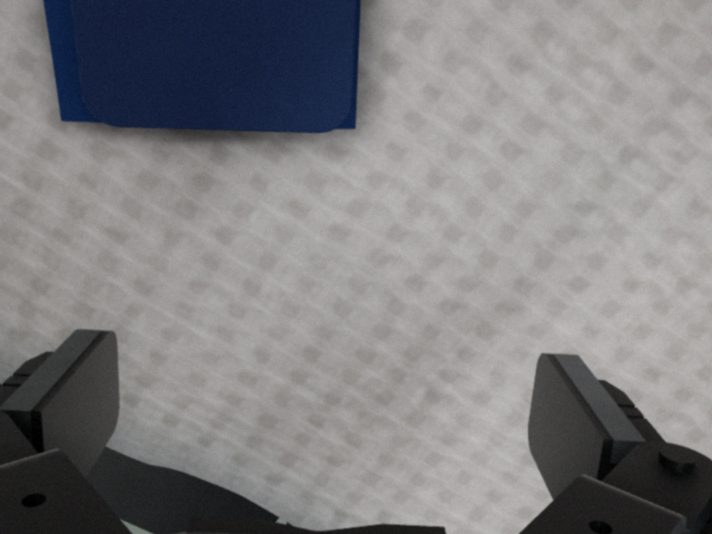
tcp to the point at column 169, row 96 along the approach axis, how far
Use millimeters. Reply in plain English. The point at column 169, row 96: 16 mm.
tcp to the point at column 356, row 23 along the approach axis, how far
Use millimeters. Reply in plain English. The point at column 356, row 23: 18 mm.
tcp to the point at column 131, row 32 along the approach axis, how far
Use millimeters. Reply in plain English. The point at column 131, row 32: 14 mm.
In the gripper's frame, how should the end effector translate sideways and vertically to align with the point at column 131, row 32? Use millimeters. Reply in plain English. Shift 40 mm left and 69 mm up.
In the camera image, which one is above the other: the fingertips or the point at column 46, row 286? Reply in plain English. The point at column 46, row 286 appears above the fingertips in the camera image.
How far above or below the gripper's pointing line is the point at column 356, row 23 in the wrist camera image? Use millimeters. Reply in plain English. Move 71 mm up.
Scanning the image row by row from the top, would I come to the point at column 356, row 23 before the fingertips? Yes.
